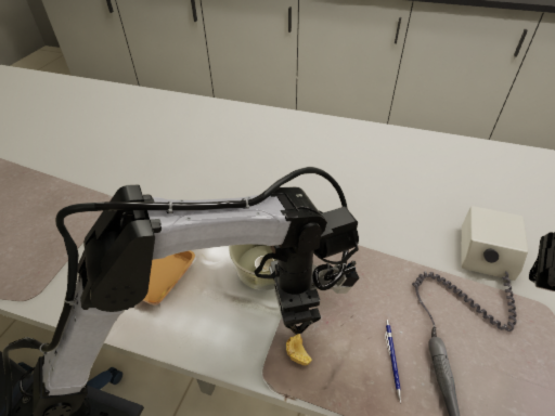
the grey rotary handpiece at (446, 388) z-depth:
0.69m.
lens-to-chair at (112, 374) distance:
1.46m.
the blue pen at (390, 342) or the point at (272, 168) farther away:
The point at (272, 168).
the coiled handpiece cord at (434, 332) vs the point at (408, 12) nearer:
The coiled handpiece cord at (434, 332).
distance from camera to the point at (99, 311):
0.49m.
camera depth of the yellow plaster dental cast at (297, 355):
0.74m.
the point at (369, 199) range from camera:
1.07m.
distance from camera to the point at (529, 9):
1.87m.
